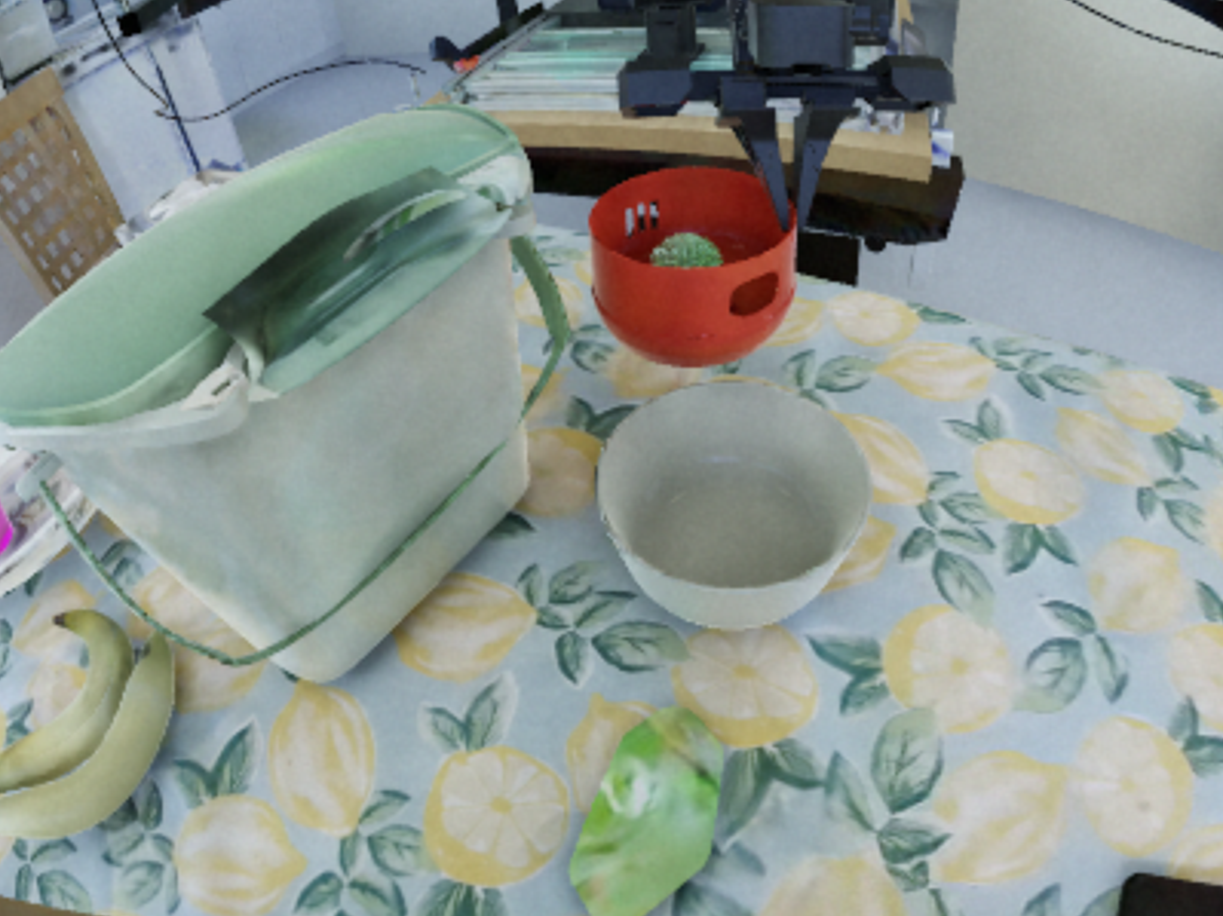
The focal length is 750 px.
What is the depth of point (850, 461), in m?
0.40
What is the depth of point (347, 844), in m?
0.33
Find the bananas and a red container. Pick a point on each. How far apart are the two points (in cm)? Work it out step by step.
Bananas: at (108, 764), depth ≈ 31.9 cm
Red container: at (691, 301), depth ≈ 37.9 cm
Difference across the image ≈ 40.5 cm
Depth difference = 37.9 − 31.9 = 6.0 cm
Straight-line distance = √(difference across the image² + depth difference²) = √(40.5² + 6.0²) = 40.9 cm
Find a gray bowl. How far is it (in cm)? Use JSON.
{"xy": [672, 488], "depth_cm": 45.5}
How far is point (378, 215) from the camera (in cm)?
25.4
